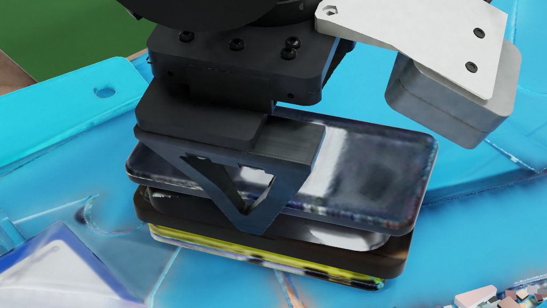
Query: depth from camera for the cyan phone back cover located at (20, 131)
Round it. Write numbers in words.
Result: Forty-seven centimetres.
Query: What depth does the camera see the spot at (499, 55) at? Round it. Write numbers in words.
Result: Thirty-one centimetres.
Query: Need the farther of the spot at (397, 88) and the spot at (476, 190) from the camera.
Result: The spot at (476, 190).
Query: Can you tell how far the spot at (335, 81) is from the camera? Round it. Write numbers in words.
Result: Fifty-one centimetres.
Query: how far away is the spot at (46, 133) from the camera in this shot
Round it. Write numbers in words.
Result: Forty-seven centimetres.
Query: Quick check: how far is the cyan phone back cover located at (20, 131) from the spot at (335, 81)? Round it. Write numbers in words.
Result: Eighteen centimetres.
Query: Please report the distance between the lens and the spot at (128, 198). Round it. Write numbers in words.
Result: Forty-five centimetres.
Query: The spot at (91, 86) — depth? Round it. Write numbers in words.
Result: Fifty centimetres.
